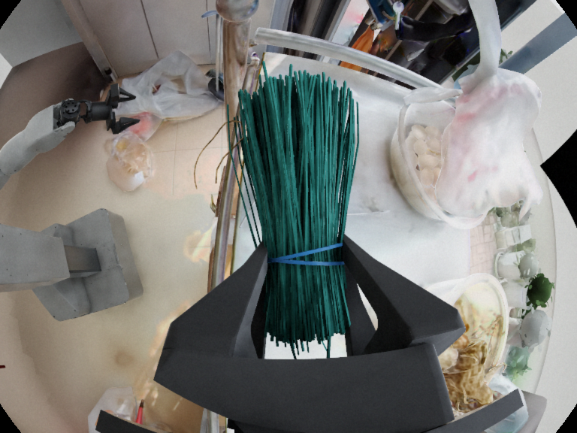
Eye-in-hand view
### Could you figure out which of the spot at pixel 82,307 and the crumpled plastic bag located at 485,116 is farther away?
spot at pixel 82,307

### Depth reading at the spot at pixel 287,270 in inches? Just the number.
3.9

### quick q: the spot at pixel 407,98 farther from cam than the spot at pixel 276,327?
Yes.

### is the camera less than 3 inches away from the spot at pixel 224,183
No.

